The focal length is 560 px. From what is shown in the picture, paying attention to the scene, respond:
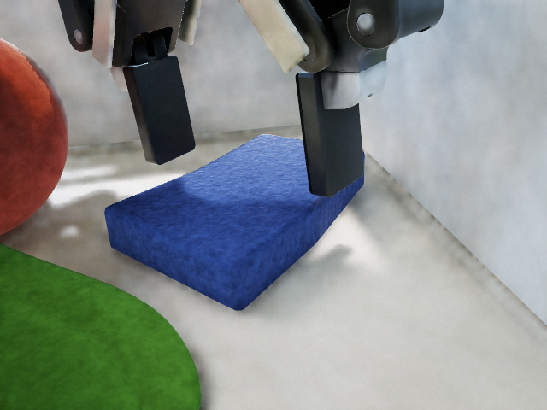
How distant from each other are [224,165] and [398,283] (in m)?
0.083

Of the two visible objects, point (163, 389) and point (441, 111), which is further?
point (441, 111)

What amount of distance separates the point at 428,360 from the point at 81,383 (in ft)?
0.258

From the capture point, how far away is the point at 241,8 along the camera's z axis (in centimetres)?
26.7

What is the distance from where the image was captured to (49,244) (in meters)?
0.193

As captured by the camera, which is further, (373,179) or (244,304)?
(373,179)

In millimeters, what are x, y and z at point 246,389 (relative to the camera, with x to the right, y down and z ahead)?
(-6, 42, 126)

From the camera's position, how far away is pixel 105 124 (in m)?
0.274

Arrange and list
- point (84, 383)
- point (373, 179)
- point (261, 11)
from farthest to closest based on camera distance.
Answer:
1. point (373, 179)
2. point (261, 11)
3. point (84, 383)

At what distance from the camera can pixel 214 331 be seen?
0.146m

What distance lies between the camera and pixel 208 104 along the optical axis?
28.0cm

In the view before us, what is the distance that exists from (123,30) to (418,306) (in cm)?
13.2

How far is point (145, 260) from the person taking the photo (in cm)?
17.5

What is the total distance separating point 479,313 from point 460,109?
0.202 ft

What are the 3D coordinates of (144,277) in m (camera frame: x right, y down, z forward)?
(-0.040, 0.022, 0.171)

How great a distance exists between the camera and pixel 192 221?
0.557 ft

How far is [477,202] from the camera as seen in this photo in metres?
0.163
